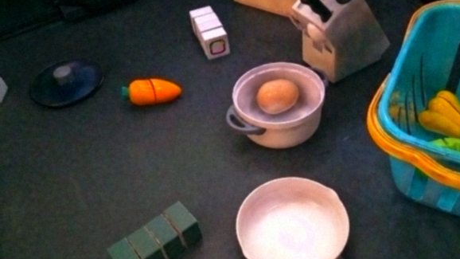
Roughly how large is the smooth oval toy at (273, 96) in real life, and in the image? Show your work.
Physical span ≈ 5.6 cm
Endpoints: (257, 102), (297, 89)
Span in pixels = √((297 - 257)² + (102 - 89)²) = 42 px
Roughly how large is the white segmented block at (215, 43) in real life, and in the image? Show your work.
Physical span ≈ 4.1 cm
Endpoints: (212, 30), (219, 56)
Span in pixels = √((219 - 212)² + (56 - 30)²) = 27 px
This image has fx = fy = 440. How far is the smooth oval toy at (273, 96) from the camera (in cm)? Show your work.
Distance = focal length · physical span / span in pixels = 440 · 5.6 / 42 = 58.7 cm
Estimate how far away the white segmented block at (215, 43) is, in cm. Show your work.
Distance = focal length · physical span / span in pixels = 440 · 4.1 / 27 = 66.8 cm
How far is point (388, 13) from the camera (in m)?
0.736
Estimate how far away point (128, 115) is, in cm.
62.9
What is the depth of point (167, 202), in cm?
52.5
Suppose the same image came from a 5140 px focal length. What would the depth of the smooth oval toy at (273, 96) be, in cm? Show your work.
Distance = focal length · physical span / span in pixels = 5140 · 5.6 / 42 = 685.3 cm
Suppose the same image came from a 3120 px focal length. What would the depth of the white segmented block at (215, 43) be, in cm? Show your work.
Distance = focal length · physical span / span in pixels = 3120 · 4.1 / 27 = 473.8 cm
